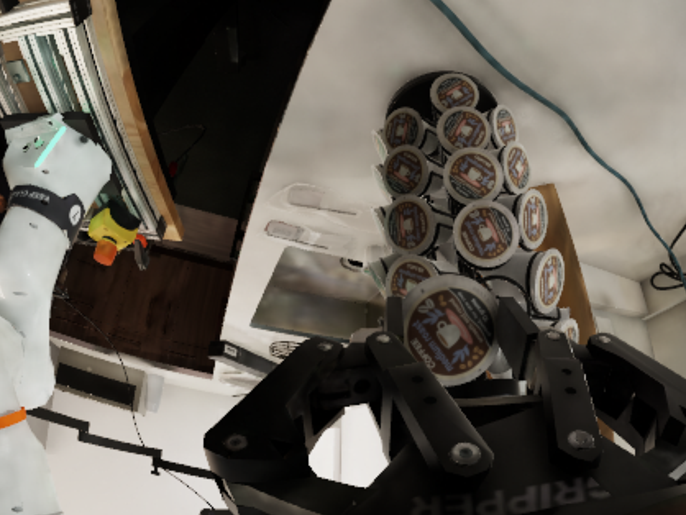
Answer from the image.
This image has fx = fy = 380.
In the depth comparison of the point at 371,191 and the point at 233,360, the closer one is the point at 371,191.
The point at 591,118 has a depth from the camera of 0.403 m.
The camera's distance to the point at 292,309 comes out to 1.263 m.
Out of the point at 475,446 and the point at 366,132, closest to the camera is the point at 475,446.
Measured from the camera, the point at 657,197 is 0.520 m away.
